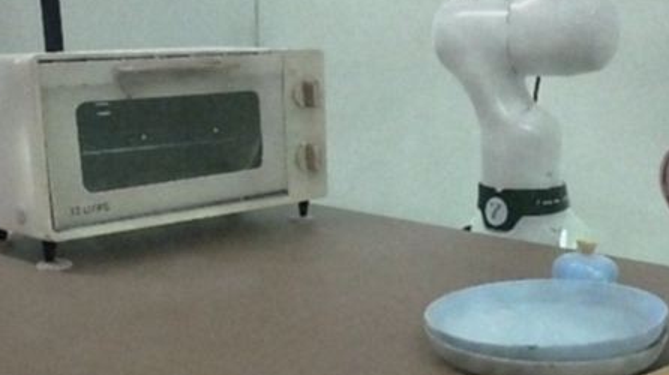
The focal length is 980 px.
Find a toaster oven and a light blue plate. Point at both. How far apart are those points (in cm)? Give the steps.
Toaster oven: pixel (35, 155), depth ≈ 91.6 cm
Light blue plate: pixel (540, 333), depth ≈ 73.7 cm
Difference in the image plane ≈ 48.8 cm
Depth difference = 91.6 − 73.7 = 17.9 cm
Straight-line distance = √(difference in the image plane² + depth difference²) = √(48.8² + 17.9²) = 52.0 cm
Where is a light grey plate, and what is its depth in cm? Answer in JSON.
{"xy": [521, 372], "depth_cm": 66.6}
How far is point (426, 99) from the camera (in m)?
1.869
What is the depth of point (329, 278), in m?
0.947
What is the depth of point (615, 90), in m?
1.625
